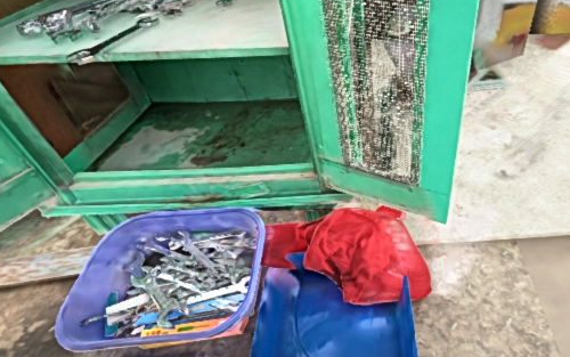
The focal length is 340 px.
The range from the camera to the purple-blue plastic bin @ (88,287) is 76 cm.
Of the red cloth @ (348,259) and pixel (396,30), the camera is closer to the red cloth @ (348,259).
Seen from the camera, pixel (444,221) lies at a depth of 54 cm.
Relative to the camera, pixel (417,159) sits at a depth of 49 cm.
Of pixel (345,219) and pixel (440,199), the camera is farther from pixel (345,219).
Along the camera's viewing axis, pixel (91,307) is 77 cm out.
